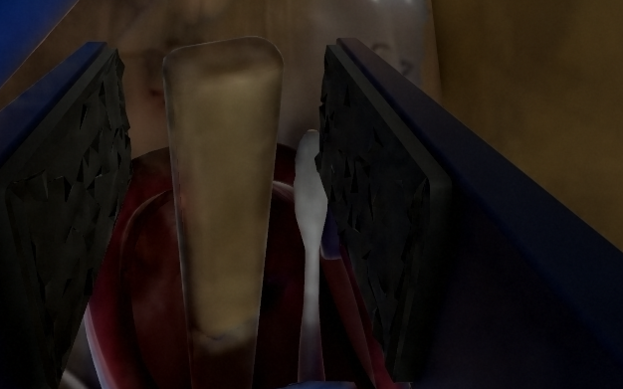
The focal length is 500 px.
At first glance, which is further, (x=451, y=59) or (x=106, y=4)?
(x=451, y=59)

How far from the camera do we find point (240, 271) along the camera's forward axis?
12.1cm

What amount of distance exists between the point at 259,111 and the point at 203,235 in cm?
3.3

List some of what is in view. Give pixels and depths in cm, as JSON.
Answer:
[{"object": "beige elongated block", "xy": [205, 129], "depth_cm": 8.6}]

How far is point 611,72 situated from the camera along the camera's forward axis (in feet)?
0.458

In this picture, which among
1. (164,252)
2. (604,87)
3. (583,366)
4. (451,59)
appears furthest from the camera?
(451,59)

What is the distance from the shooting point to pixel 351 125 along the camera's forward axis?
7.0 centimetres

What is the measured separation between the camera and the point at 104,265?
10.7 cm

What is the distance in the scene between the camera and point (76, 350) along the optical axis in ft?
0.562

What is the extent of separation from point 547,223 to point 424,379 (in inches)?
0.92

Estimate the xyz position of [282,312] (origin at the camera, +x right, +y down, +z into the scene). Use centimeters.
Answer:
(-1.2, 4.3, 18.8)

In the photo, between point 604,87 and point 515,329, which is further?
point 604,87

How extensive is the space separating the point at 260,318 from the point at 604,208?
0.112m

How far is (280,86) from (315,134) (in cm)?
2.6

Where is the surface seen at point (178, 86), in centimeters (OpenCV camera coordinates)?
(-2.2, -1.8, 7.9)

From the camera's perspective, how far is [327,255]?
0.135m

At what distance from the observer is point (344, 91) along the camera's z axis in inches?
2.87

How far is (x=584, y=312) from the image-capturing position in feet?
0.102
